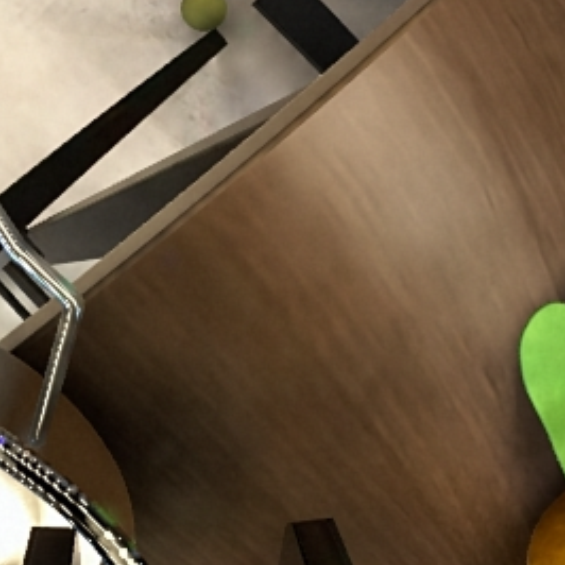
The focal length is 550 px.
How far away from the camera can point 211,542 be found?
10.6 cm

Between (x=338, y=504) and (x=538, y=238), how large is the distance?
0.215 feet

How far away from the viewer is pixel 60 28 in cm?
66.3

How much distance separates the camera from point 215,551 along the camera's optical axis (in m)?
0.107

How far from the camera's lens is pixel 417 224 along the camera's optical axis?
9.5 centimetres

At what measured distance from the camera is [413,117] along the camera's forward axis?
0.290ft

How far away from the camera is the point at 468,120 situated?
9.2cm

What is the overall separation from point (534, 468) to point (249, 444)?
76 mm

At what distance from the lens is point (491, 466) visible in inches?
4.73

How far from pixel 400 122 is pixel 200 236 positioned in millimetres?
38

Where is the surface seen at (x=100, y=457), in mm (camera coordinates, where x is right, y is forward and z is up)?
(-27, 81, -28)

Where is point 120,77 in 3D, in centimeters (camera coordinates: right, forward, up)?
(-22.3, 70.8, 28.7)

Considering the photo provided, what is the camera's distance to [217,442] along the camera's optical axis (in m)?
0.098

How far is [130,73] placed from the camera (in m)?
0.711

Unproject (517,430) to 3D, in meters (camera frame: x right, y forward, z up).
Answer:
(0.055, 0.119, -0.035)

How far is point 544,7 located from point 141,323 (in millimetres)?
94

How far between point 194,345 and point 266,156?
33mm

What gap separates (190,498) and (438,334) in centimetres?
5.5
